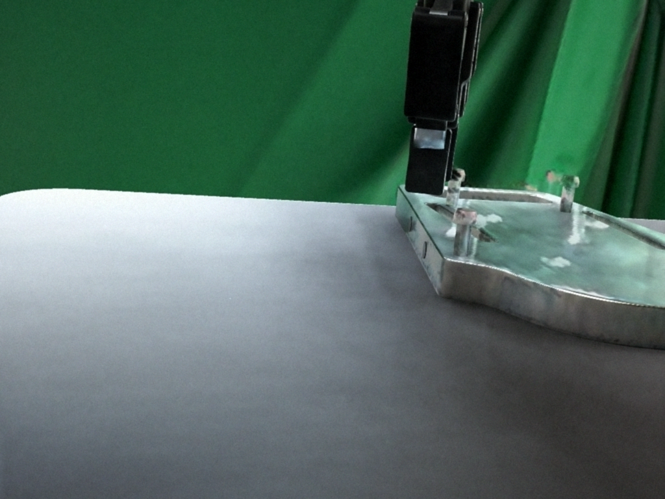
Q1. Find which of the spot at x=84, y=436 and the pale green board at x=483, y=258 lies farther from the camera.
A1. pale green board at x=483, y=258

Q2. Find which of the spot at x=152, y=356 and the spot at x=152, y=235 lies farther from the camera.
A2. spot at x=152, y=235

Q3. Find which of the spot at x=294, y=315 and the spot at x=136, y=431 lies farther from the camera.
A3. spot at x=294, y=315

Q4. Find which of the spot at x=354, y=349 and the spot at x=462, y=307 lies farther from the camera.
A4. spot at x=462, y=307

Q5. how far apart the pale green board at x=483, y=258 and the spot at x=152, y=235
(in cm)
A5. 19.0

Q6. How far is the spot at x=152, y=356 away from the spot at x=84, y=436 in cm?
A6. 8.0

